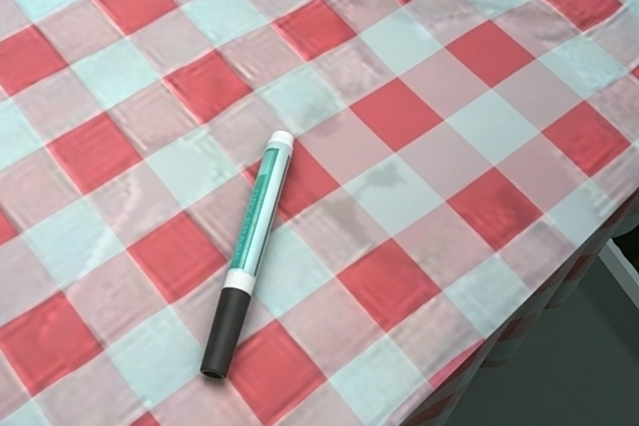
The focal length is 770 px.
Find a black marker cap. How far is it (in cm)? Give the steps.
Position in the image: (222, 331)
Edge pixels: (211, 377), (238, 288)
Size in the image = √((238 − 211)² + (377 − 288)²) = 93 px
Actual size ≈ 4.6 cm
Distance from the camera = focal length × actual size ÷ size in the image = 770 × 4.6 ÷ 93 = 38.1 cm
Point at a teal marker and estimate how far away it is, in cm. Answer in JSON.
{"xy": [265, 204], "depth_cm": 41.6}
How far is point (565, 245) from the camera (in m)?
0.433
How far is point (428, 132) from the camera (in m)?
0.462
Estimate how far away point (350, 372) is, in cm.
39.3
